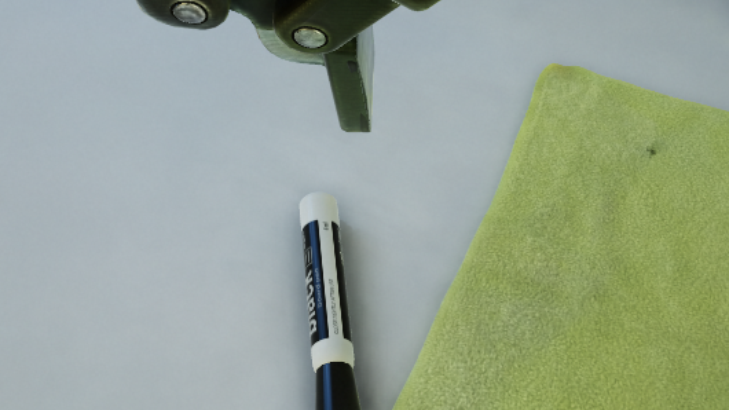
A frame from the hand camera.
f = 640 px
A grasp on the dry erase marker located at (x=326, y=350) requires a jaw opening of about 1.7 cm.
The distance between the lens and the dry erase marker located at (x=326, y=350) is 25.3 cm.
